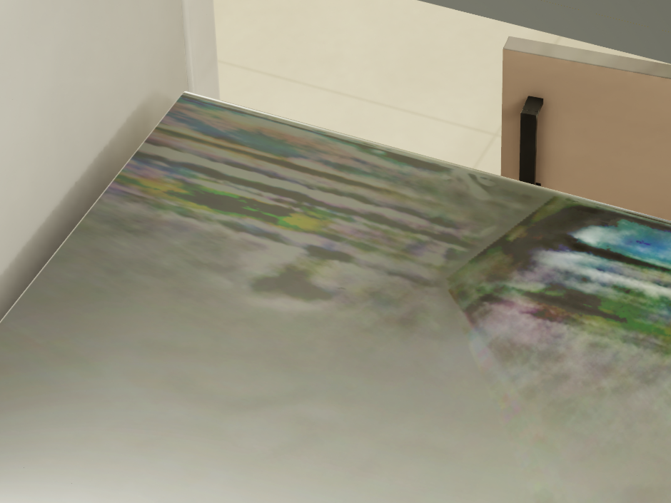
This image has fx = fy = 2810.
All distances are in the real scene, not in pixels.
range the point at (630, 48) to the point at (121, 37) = 1.0 metres
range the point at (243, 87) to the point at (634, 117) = 1.3 metres
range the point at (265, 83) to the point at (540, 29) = 2.3 metres
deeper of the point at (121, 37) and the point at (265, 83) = the point at (265, 83)
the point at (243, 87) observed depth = 3.6 metres
